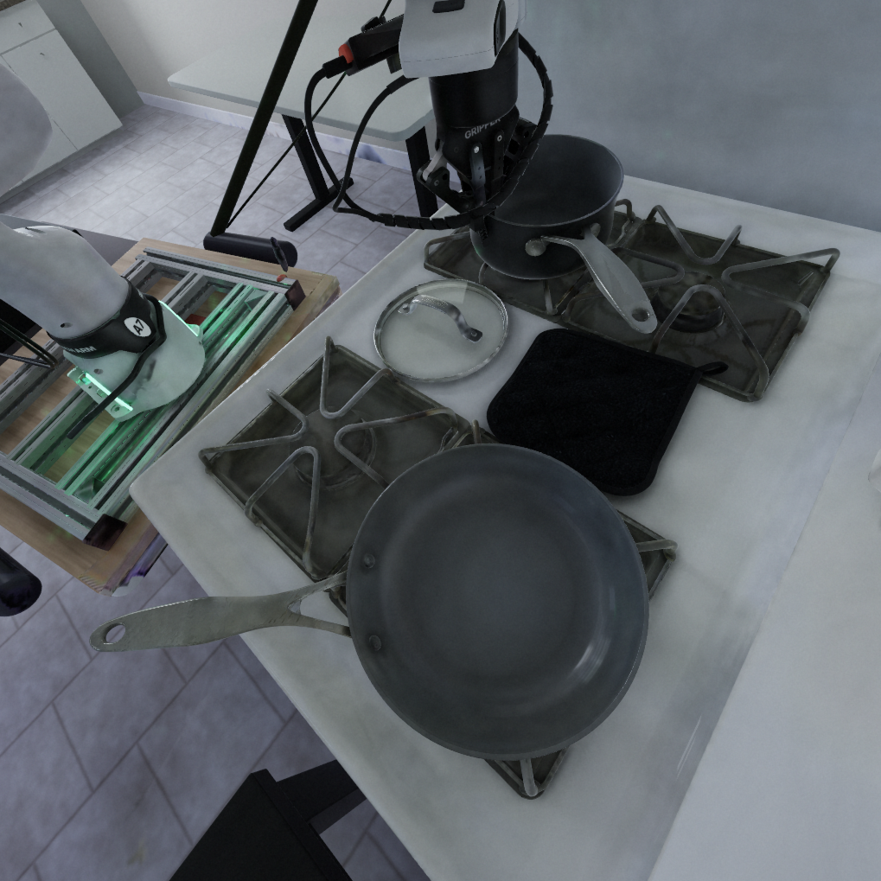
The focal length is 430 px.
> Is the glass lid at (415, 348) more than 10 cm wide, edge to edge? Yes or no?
yes
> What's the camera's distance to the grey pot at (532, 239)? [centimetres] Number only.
45.2
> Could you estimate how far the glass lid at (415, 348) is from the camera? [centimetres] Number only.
51.7
